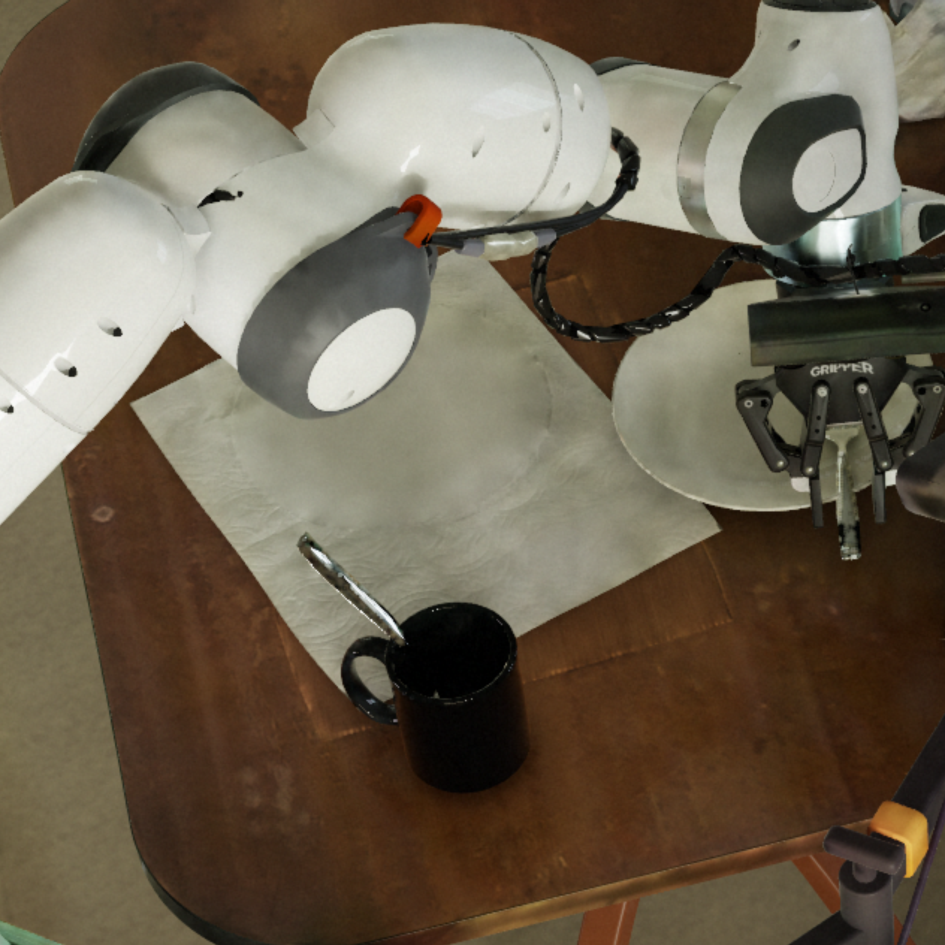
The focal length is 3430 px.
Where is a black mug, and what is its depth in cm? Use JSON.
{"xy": [465, 633], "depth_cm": 217.1}
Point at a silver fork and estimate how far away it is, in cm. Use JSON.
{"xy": [853, 524], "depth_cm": 224.2}
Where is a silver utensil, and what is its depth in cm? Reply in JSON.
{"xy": [361, 603], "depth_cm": 212.7}
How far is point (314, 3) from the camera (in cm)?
274.0
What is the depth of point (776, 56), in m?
2.050
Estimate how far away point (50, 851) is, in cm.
320.0
